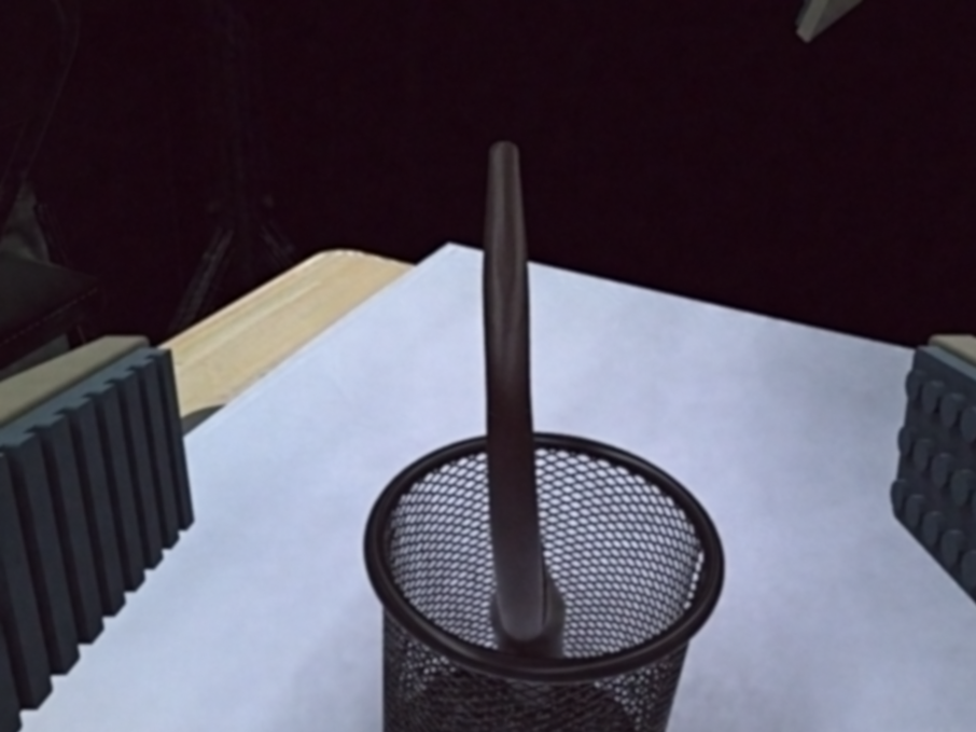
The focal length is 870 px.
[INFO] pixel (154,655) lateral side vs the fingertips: left
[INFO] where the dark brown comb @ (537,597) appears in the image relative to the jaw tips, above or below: below
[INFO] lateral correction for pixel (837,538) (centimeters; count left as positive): -13.5
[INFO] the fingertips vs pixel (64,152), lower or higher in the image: lower
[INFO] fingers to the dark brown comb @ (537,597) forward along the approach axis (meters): 0.019
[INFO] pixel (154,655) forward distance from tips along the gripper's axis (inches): 6.4
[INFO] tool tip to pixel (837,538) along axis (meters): 0.247
